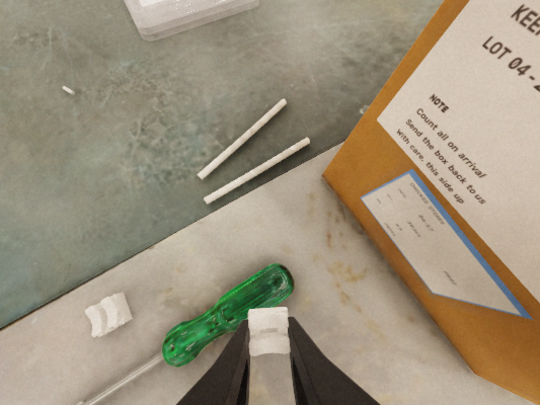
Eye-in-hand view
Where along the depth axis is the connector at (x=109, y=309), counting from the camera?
13.2 centimeters
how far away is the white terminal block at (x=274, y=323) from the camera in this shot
9.5 centimeters
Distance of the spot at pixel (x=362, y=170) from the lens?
12.6 centimeters
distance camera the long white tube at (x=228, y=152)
17.7 centimeters
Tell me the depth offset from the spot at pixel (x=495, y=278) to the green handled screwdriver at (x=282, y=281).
4.2 centimeters
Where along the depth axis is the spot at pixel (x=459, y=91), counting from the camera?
6.7 centimeters
